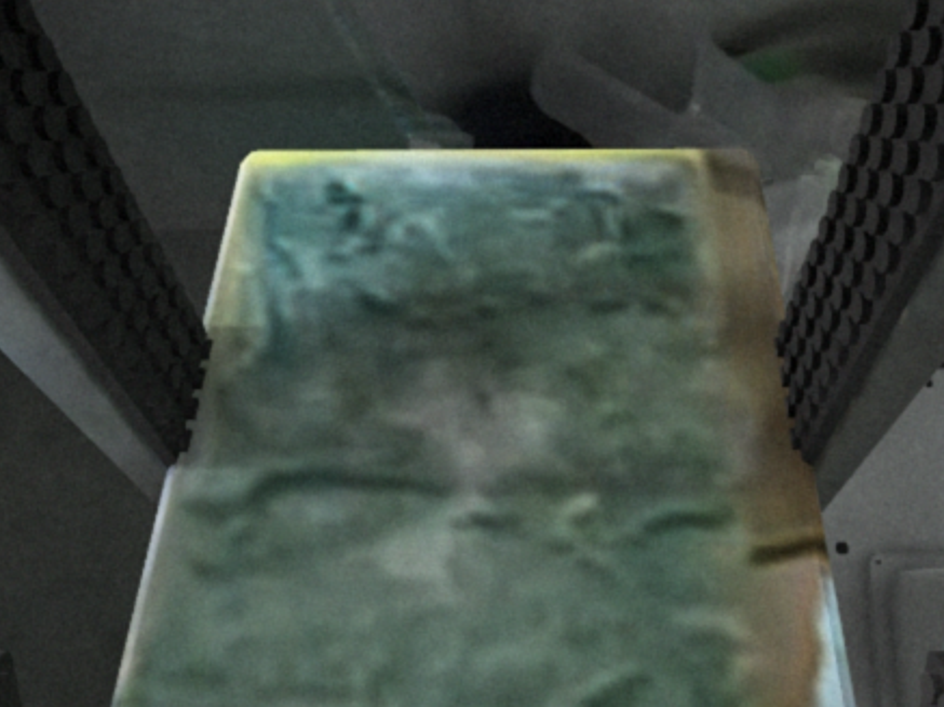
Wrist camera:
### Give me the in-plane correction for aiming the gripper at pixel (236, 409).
Left by 0.033 meters and up by 0.026 meters

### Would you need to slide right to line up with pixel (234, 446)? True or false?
False

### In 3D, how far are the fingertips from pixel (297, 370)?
Approx. 0.045 meters

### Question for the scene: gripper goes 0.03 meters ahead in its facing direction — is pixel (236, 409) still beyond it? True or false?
False

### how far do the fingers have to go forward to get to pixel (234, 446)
Approx. 0.012 meters

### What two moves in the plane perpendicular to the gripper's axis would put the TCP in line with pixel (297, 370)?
Left by 0.025 meters and up by 0.030 meters

